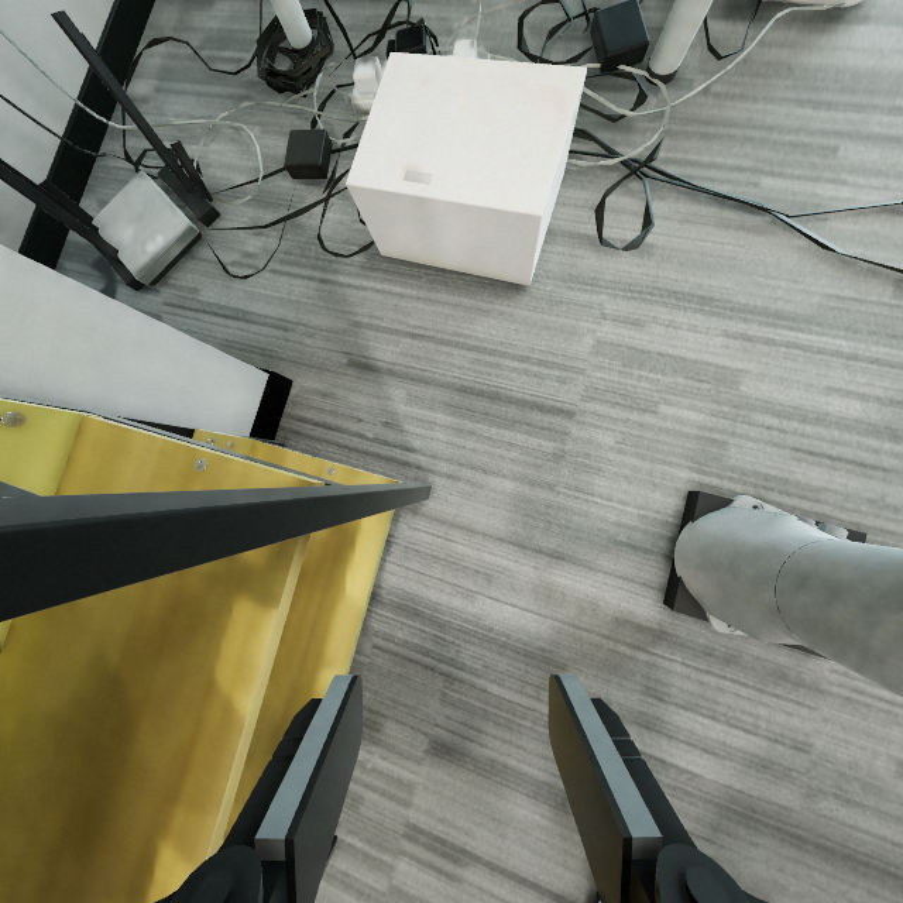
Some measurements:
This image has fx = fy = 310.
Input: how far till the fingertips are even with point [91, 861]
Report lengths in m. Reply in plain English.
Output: Looking down the gripper's axis, the fingertips are behind point [91, 861] by 0.126 metres.
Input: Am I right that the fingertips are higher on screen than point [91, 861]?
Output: Yes.
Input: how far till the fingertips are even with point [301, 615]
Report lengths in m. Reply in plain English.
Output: Looking down the gripper's axis, the fingertips are behind point [301, 615] by 0.324 metres.
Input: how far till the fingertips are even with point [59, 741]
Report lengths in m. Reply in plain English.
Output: Looking down the gripper's axis, the fingertips are behind point [59, 741] by 0.145 metres.
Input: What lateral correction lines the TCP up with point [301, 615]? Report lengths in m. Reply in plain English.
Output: For the fingers to line up with point [301, 615], the hand should shift 0.206 metres to the left.
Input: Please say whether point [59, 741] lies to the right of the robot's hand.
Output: no
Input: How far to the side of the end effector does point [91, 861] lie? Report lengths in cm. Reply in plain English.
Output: The horizontal offset in the image from the tool tip to point [91, 861] is 26.8 centimetres to the left.
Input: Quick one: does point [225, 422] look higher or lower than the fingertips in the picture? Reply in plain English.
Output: In the picture, point [225, 422] appears higher than the fingertips.
